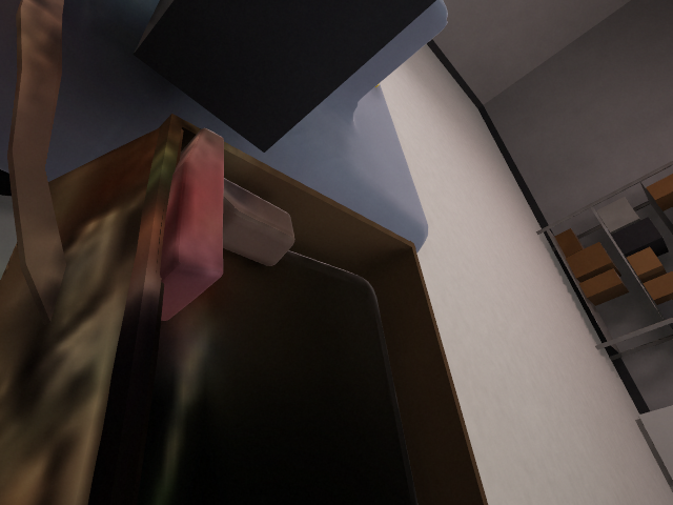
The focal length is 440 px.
How far from the camera would you say the pinkish-red block at (192,268) is?
[A] 13.4 cm
[B] 7.0 cm
Answer: A
How far from the camera would you say pixel (74,172) is?
[A] 19.3 cm
[B] 35.8 cm
Answer: A
How far from the camera would you say pixel (27,63) is?
[A] 1.8 cm
[B] 3.8 cm
[C] 7.7 cm
[D] 15.6 cm
Answer: D
How far from the camera would you say pixel (427,458) is?
[A] 34.2 cm
[B] 17.2 cm
[C] 24.3 cm
[D] 48.1 cm
Answer: C
How far from the camera would you say pixel (447,387) is?
[A] 25.1 cm
[B] 11.9 cm
Answer: A
How far from the camera would you say pixel (70,431) is?
[A] 1.1 cm
[B] 2.4 cm
[C] 11.5 cm
[D] 5.3 cm
Answer: C
I'm wondering how far pixel (86,501) is from the pinkish-red block at (192,268).
[A] 26.6 cm
[B] 54.6 cm
[C] 6.3 cm
[D] 12.9 cm
Answer: C
What distance is pixel (207,458) from the camera at?
[A] 3.4 cm
[B] 30.4 cm
[C] 7.0 cm
[D] 14.6 cm
Answer: D
